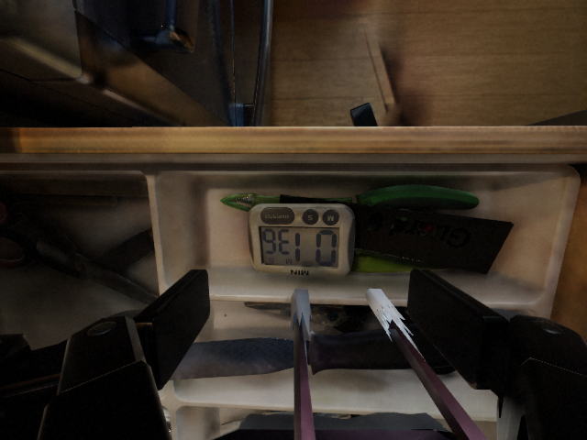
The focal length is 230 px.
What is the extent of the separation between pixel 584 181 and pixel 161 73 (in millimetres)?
322

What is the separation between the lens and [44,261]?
0.673 feet

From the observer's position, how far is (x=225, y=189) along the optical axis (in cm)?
19.9

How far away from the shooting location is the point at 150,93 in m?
0.188

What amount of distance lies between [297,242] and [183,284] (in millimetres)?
111

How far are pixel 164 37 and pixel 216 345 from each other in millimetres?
232

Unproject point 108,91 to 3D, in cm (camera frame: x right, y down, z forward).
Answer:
(-12.1, -8.4, 14.9)

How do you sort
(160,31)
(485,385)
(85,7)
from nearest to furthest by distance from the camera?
(485,385) → (85,7) → (160,31)

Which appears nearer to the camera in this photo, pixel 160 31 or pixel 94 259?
pixel 160 31

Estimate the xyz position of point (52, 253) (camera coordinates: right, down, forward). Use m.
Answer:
(-0.216, 0.030, 0.204)

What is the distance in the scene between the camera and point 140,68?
17.6cm

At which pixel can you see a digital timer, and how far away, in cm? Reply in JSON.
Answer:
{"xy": [318, 239], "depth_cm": 17.8}

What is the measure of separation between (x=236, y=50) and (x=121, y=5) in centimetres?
31.2

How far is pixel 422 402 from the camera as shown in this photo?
0.597 ft

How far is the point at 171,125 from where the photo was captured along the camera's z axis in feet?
0.765

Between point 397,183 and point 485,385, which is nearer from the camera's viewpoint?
point 485,385

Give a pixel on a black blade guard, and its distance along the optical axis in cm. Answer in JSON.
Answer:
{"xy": [419, 244], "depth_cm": 18.2}

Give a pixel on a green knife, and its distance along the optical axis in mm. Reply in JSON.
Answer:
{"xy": [392, 195], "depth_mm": 178}

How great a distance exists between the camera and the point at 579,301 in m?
0.144

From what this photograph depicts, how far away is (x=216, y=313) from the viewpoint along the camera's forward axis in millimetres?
218
